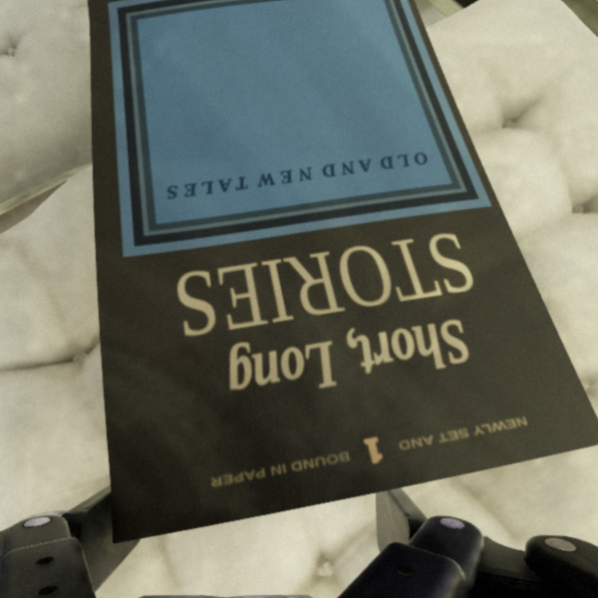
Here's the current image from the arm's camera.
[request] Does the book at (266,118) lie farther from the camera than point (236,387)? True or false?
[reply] True
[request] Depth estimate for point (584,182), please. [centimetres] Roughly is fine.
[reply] 20 centimetres
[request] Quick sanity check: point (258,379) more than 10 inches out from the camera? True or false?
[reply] False
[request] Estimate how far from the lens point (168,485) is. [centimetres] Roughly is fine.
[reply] 10 centimetres
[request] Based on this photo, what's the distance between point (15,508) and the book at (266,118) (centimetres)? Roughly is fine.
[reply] 18 centimetres
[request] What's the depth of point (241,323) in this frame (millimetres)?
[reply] 114 millimetres
